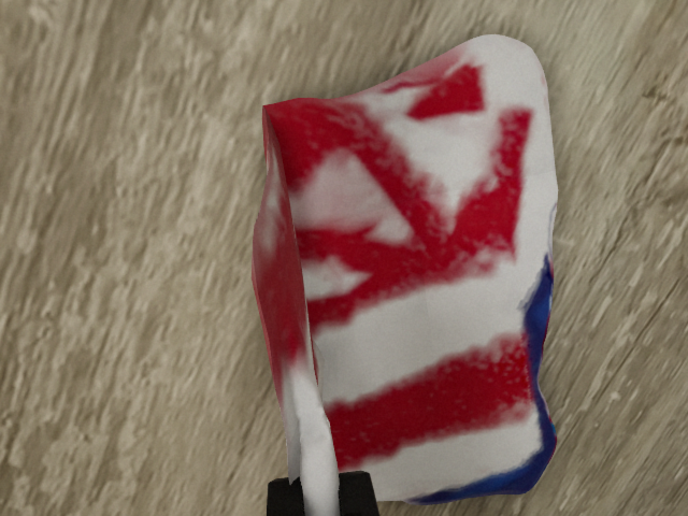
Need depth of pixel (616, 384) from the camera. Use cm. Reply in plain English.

Approximately 32.4 cm.

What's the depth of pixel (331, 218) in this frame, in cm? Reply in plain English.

The depth is 25.7 cm.

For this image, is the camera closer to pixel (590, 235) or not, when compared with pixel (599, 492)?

Yes.

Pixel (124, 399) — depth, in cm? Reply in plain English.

Its depth is about 29.8 cm.

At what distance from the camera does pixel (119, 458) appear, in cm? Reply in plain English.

Maybe 30.9 cm.

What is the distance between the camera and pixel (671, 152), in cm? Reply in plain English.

Close to 28.3 cm.

